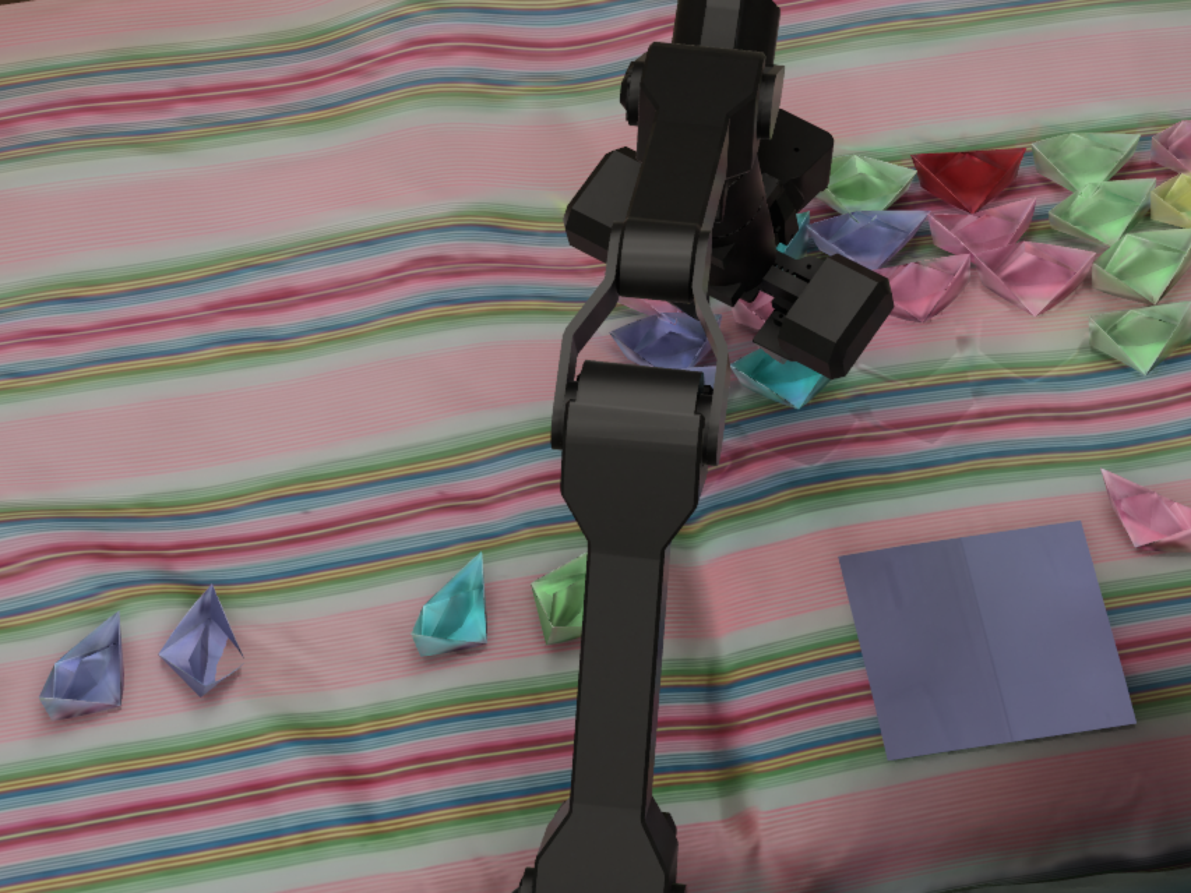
* **breadth of the lavender paper square at pixel (996, 671):** 14 cm.
* **depth to the teal paper boat at pixel (467, 623):** 306 cm.
